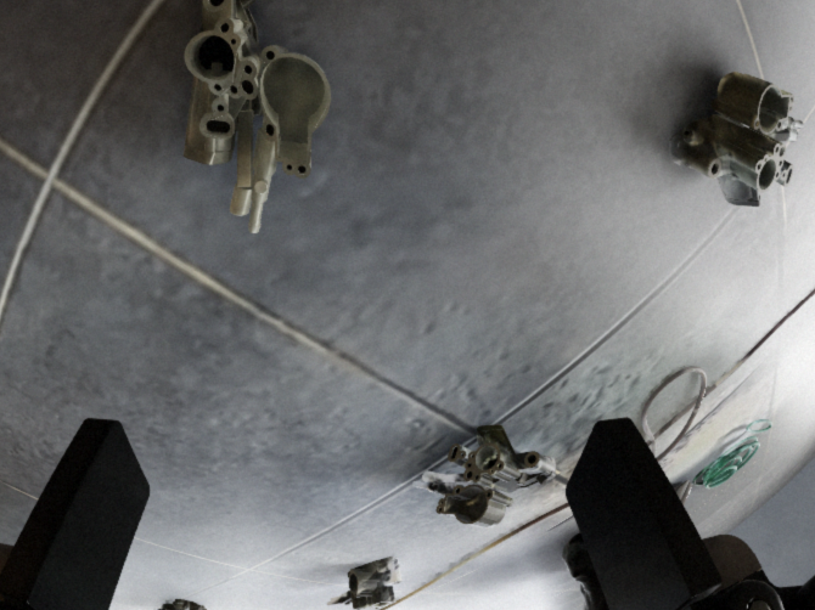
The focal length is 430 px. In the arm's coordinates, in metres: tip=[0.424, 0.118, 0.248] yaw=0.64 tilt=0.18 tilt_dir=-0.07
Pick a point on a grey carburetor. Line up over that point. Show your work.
Grey carburetor: pixel (743, 159)
Spot straight below the gripper: (307, 154)
Offset right in the image ≈ 0.278 m
Offset up in the image ≈ 0.030 m
Image right, in the arm's axes = (cos(yaw), sin(yaw)) = (cos(0.64), sin(0.64)) = (0.802, 0.597)
Image up, in the arm's axes = (-sin(yaw), cos(yaw)) = (-0.597, 0.802)
Move = offset right × image right + offset up × image up = 0.278 × (0.802, 0.597) + 0.030 × (-0.597, 0.802) = (0.205, 0.190) m
New position = tip + move = (0.424, 0.118) + (0.205, 0.190) = (0.629, 0.308) m
Length of the move = √(0.205² + 0.190²) = 0.280 m
Already lined up (within 0.02 m)? 0.280 ≥ 0.02, so no
